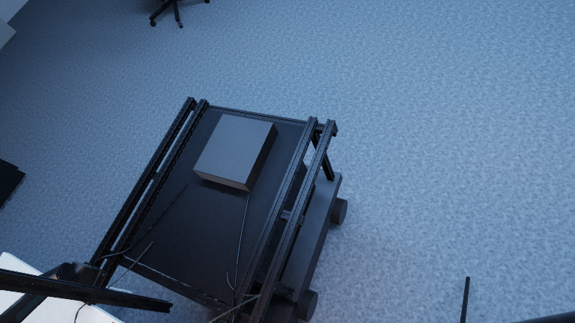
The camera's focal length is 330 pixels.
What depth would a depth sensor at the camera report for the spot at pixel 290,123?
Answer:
1.27 m.
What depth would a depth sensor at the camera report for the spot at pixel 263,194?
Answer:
1.15 m.
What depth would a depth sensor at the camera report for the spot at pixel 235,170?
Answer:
1.15 m.
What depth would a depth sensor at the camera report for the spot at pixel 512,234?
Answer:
1.53 m.
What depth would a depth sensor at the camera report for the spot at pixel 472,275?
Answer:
1.50 m.
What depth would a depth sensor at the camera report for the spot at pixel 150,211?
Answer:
1.25 m.
